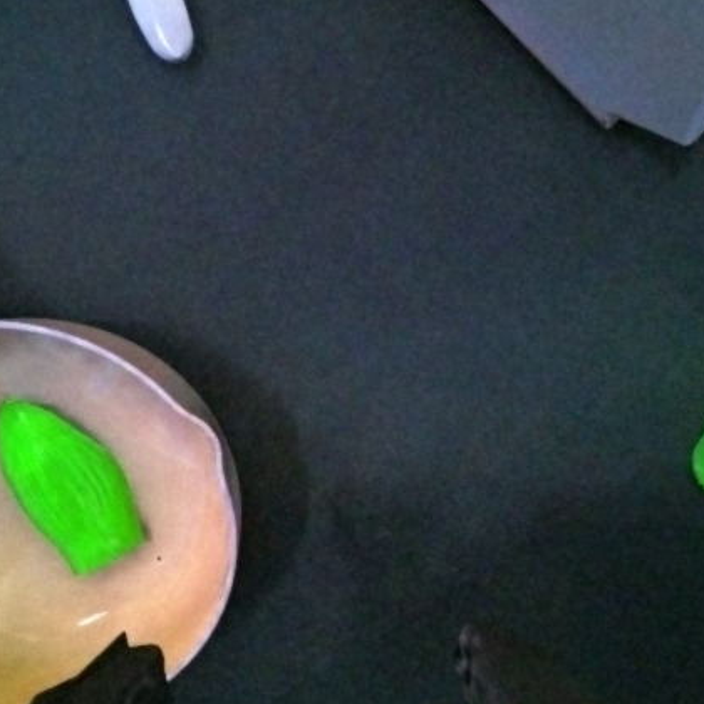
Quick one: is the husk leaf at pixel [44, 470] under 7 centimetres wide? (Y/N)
Y
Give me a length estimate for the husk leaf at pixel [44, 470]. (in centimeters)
Somewhere around 5.8 centimetres.
